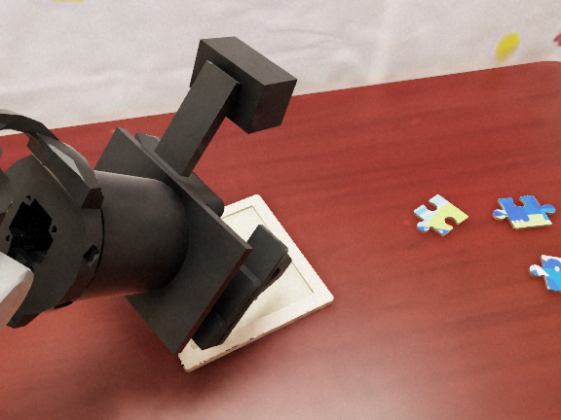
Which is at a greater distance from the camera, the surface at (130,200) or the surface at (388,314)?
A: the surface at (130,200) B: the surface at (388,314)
B
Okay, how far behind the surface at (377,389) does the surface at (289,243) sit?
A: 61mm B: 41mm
A
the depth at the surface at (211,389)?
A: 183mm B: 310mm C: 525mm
B
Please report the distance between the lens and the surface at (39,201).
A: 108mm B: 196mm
B
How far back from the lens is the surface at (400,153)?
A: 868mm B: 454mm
B
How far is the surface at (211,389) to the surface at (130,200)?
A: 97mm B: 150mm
B
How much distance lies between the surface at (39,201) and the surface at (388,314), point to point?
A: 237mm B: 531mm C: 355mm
A
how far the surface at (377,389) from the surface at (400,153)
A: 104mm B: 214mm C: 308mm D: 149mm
B
